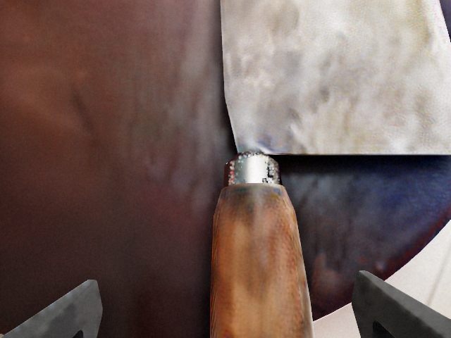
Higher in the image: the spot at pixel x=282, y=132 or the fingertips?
The spot at pixel x=282, y=132
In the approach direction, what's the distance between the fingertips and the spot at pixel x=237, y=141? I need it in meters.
0.047m
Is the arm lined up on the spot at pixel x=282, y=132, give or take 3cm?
No
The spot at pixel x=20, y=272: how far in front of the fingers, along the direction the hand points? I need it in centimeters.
2.6cm
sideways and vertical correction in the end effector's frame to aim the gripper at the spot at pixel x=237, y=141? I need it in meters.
0.006m to the right / 0.035m up
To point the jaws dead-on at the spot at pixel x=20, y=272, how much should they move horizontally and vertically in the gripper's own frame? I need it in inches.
3.3in to the left / 0.5in down
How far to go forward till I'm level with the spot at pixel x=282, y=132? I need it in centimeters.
5.0cm
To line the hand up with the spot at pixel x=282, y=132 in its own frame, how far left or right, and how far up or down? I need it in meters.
0.025m to the right / 0.038m up
